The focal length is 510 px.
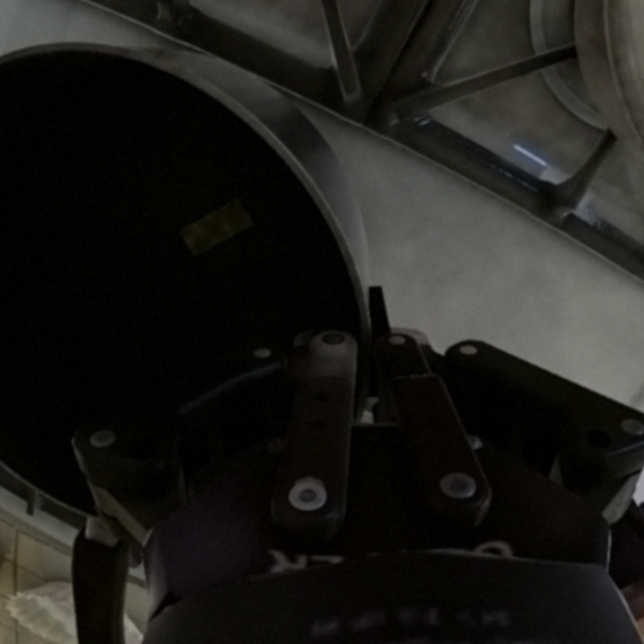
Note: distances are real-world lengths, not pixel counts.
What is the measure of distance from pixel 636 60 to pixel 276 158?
146 mm

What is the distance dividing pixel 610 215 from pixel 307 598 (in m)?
0.30

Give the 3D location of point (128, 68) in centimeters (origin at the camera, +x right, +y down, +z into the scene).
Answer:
(-8.2, -10.1, 18.2)

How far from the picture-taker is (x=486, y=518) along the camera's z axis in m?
0.08

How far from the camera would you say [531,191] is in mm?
249

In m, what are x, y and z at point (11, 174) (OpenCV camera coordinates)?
(-0.148, -0.064, 0.205)

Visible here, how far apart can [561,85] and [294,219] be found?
0.18 meters

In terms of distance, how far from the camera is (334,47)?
0.669ft

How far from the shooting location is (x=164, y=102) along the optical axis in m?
0.19

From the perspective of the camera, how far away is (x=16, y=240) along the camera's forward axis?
8.86 inches

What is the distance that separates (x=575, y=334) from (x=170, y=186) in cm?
24.9

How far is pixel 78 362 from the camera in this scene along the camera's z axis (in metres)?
0.25

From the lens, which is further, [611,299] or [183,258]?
[611,299]

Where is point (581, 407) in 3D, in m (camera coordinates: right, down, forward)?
(0.057, 0.021, 0.104)

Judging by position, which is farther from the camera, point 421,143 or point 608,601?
point 421,143

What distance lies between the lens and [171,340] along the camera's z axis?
0.804 feet

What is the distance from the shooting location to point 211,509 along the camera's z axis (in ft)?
0.28

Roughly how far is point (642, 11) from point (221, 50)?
190mm

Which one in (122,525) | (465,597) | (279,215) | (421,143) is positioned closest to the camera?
(465,597)

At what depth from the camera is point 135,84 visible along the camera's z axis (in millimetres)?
188

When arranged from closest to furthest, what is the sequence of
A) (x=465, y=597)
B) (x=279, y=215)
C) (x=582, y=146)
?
(x=465, y=597) → (x=279, y=215) → (x=582, y=146)

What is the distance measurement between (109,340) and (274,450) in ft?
0.58

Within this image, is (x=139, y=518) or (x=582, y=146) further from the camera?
(x=582, y=146)
